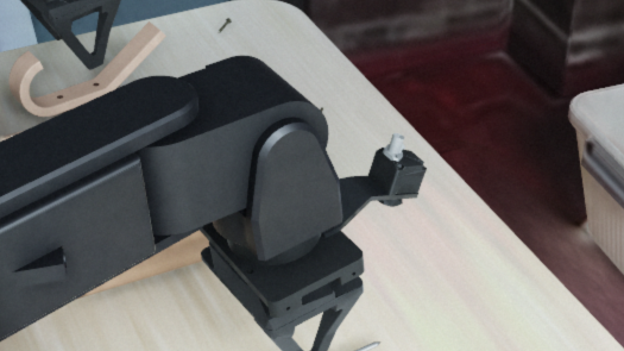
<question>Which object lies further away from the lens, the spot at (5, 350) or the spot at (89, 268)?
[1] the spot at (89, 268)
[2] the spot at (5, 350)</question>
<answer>2</answer>
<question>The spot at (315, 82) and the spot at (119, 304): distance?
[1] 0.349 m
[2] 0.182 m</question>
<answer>1</answer>
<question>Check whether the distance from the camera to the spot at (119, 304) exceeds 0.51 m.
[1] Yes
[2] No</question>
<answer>1</answer>
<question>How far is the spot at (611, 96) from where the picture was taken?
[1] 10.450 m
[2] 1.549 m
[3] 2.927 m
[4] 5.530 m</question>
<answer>2</answer>
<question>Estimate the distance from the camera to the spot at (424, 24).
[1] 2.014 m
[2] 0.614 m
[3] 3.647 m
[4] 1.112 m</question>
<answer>1</answer>
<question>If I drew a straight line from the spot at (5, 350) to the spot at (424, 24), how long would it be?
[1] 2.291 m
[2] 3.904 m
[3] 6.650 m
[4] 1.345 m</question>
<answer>4</answer>
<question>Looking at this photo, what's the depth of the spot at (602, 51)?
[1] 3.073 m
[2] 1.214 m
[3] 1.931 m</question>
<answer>3</answer>
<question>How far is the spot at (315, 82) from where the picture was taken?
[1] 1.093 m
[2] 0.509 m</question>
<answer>1</answer>
